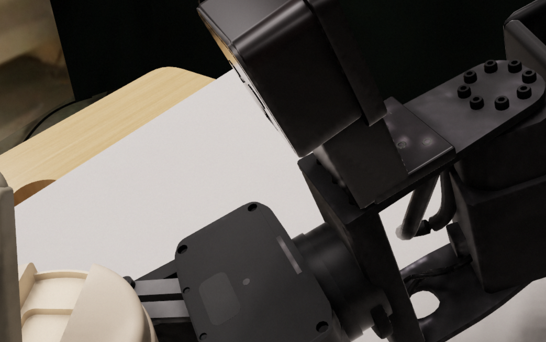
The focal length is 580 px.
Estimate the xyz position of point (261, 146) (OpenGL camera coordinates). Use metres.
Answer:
(-0.010, 0.021, -0.494)

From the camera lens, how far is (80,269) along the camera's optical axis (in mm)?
378

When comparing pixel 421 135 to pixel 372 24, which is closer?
pixel 421 135

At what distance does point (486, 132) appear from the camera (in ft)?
0.644

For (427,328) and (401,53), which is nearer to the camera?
(427,328)

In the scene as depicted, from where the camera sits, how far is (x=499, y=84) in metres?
0.211

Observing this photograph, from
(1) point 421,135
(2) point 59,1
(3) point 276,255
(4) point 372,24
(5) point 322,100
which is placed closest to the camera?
(5) point 322,100

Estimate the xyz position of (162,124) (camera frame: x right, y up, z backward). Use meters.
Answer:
(-0.101, 0.043, -0.530)

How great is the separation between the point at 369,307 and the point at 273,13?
120 millimetres

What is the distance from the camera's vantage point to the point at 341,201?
7.79 inches

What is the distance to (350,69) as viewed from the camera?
153 millimetres

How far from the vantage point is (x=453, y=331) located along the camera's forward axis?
24.9cm

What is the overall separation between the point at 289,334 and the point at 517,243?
0.345 ft

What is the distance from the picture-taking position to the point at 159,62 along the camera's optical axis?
198.0 cm

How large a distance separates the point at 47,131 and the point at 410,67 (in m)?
1.110

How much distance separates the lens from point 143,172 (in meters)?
0.467

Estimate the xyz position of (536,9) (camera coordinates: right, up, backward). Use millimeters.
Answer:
(118, 72, -264)

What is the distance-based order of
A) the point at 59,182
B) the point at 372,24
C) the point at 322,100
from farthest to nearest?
the point at 372,24
the point at 59,182
the point at 322,100

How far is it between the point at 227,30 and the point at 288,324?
0.101 meters

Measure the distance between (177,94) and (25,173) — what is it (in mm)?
184

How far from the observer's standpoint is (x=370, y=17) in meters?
1.464

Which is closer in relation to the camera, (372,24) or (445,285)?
(445,285)

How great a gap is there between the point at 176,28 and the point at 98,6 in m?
0.244
